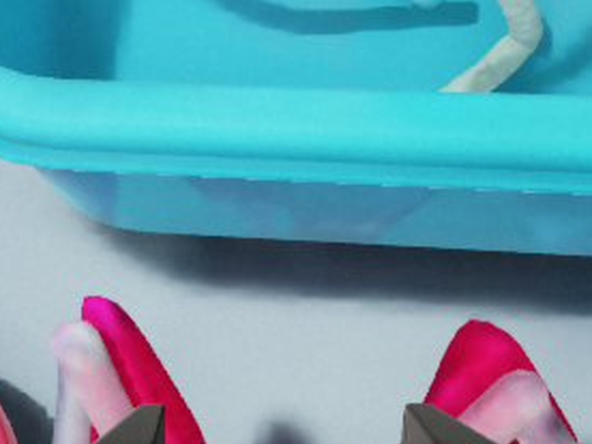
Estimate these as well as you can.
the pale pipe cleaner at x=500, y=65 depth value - 252 mm
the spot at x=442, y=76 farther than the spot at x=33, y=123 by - 64 mm
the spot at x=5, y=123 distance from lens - 195 mm
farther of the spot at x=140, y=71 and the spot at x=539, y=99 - the spot at x=140, y=71
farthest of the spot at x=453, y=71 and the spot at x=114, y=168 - the spot at x=453, y=71
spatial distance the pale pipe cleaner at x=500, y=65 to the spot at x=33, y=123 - 102 mm
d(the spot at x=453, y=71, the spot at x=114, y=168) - 91 mm
